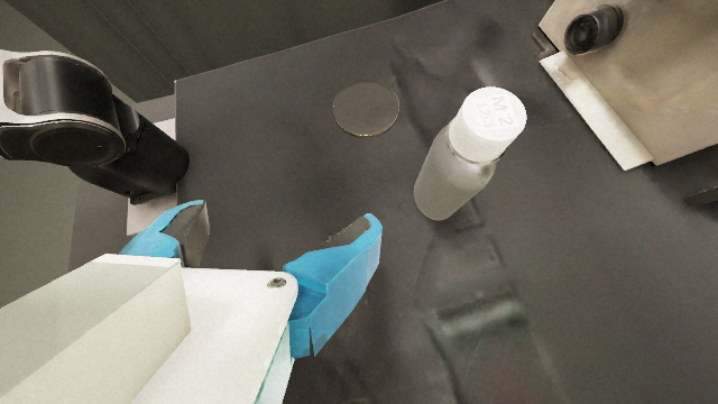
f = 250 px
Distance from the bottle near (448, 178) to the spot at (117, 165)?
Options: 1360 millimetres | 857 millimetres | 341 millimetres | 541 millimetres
341 millimetres

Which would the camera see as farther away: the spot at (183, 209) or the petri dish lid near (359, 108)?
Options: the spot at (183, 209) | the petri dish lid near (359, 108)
the petri dish lid near (359, 108)

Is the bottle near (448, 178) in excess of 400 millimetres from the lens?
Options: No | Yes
No

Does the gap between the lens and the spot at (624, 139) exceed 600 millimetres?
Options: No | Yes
No

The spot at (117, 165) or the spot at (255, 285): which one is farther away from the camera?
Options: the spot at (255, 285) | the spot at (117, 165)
the spot at (117, 165)

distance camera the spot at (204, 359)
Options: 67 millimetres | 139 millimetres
67 millimetres

